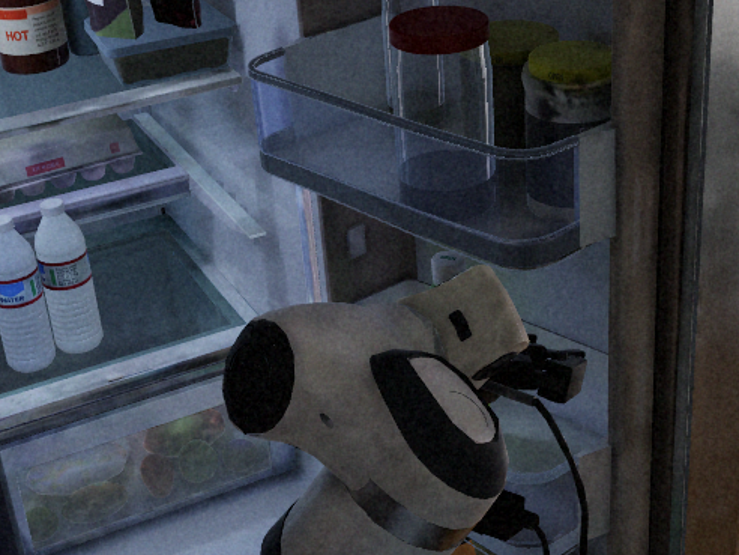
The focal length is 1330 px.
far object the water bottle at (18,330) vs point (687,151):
The water bottle at (18,330)
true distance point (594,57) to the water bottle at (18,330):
90.6 centimeters
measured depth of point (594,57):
100.8 centimeters
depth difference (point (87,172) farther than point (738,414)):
58.2 centimeters
